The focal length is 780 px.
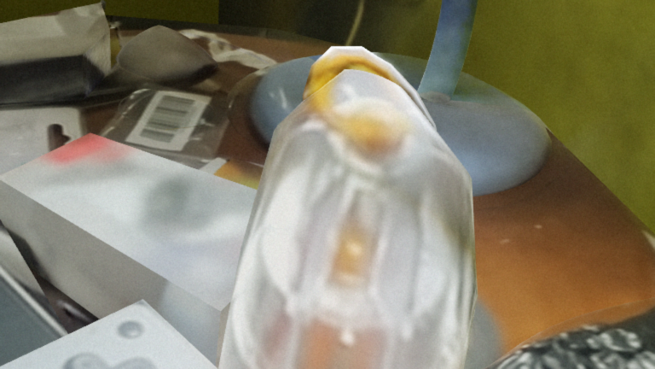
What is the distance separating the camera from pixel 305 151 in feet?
0.435

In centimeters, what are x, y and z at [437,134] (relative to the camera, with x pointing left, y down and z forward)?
(-1.9, -0.9, 13.6)

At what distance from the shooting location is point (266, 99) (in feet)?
1.196

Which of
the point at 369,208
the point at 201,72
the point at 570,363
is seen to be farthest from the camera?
the point at 201,72

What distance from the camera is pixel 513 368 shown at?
20.8cm

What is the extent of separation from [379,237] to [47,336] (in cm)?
12.5

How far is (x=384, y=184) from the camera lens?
0.128 m

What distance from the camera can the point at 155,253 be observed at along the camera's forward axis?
22.2 cm

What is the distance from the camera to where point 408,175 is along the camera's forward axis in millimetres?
129

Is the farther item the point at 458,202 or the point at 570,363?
the point at 570,363

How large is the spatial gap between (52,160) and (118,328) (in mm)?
87

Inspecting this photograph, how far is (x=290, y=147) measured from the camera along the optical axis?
13.5cm

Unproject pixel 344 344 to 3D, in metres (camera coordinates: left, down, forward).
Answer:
(-0.003, 0.027, 0.133)

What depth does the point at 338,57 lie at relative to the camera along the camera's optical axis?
138mm

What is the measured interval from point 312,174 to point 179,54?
285 millimetres

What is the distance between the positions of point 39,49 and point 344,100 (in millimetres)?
261

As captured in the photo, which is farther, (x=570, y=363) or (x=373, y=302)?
(x=570, y=363)
